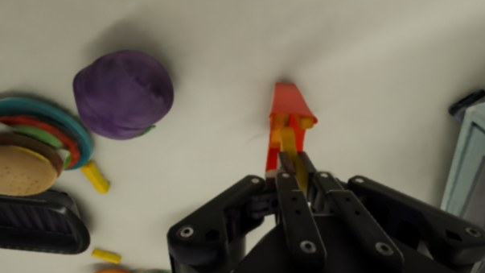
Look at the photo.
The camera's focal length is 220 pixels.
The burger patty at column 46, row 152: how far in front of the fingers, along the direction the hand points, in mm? About 47mm, forward only.
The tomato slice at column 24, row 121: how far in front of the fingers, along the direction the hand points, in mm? About 55mm, forward only.
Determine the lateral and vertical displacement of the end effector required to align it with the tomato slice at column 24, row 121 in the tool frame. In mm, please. The gripper should go 249mm left and 22mm up.
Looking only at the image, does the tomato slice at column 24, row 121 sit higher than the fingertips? Yes.
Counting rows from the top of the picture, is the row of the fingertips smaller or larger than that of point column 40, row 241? The row number is smaller for the fingertips.
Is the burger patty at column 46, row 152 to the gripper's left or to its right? Hmm, left.
